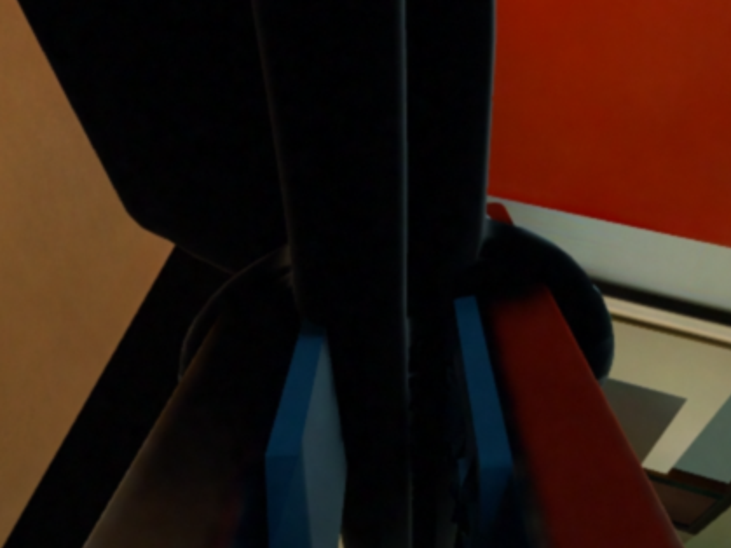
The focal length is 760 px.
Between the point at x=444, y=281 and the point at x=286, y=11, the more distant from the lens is the point at x=444, y=281.
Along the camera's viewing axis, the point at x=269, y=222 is 160 millimetres out.
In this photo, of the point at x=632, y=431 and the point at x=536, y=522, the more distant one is the point at x=632, y=431.
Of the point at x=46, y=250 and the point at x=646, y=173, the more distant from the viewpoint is the point at x=646, y=173.
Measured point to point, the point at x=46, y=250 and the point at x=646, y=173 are 416 millimetres apart.
